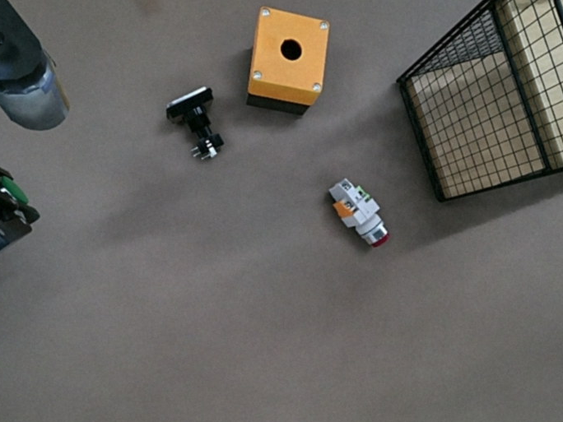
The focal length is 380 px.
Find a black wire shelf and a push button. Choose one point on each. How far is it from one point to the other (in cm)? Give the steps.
Black wire shelf: pixel (557, 99), depth: about 31.4 cm
Push button: pixel (367, 224), depth: about 41.9 cm
Offset across the image: about 16.2 cm
Depth offset = 41.9 - 31.4 = 10.5 cm
Total distance = sqrt(offset across the image^2 + depth offset^2) = sqrt(16.2^2 + 10.5^2) = 19.3 cm
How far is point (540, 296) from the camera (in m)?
0.487
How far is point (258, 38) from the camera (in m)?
0.376
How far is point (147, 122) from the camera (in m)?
0.418
